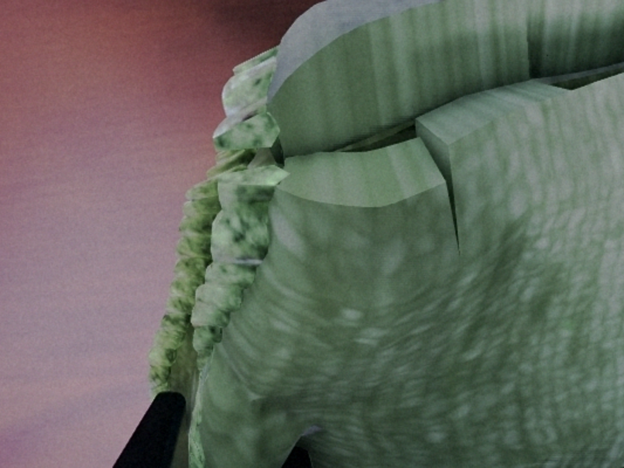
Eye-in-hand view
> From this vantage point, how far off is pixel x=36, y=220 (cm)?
25.0 cm
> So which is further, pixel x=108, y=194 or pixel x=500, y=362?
Pixel x=108, y=194
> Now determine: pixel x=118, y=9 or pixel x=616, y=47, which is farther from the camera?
Pixel x=118, y=9
